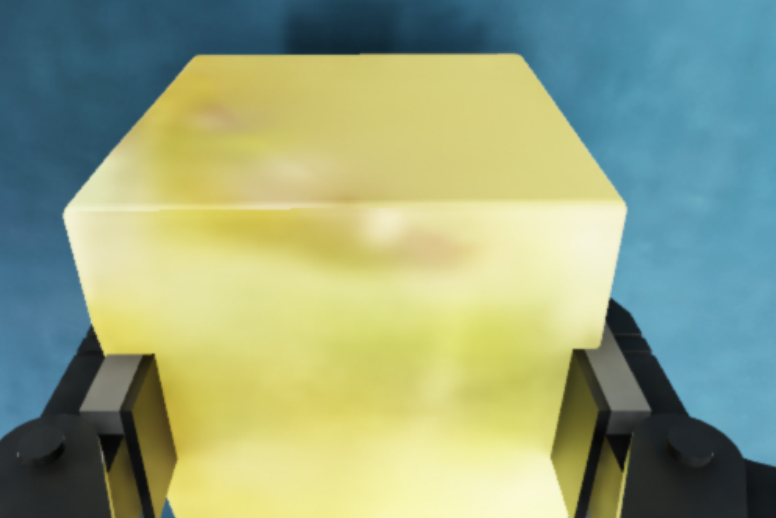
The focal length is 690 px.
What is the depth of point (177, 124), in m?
0.108
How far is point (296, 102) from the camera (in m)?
0.117
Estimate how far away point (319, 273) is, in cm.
8.9
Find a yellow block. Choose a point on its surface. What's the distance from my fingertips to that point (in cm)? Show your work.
Where the fingertips would meet: pixel (363, 316), depth ≈ 12.2 cm
Yellow block: pixel (384, 321), depth ≈ 9.4 cm
Ahead = object depth - fingertip depth = 9.4 - 12.2 = -2.8 cm
Right of the fingertips ≈ 0.3 cm
Down from the fingertips ≈ -0.3 cm
Straight-line distance = √(ahead² + right² + down²) = √((-2.8)² + 0.3² + (-0.3)²) = 2.8 cm
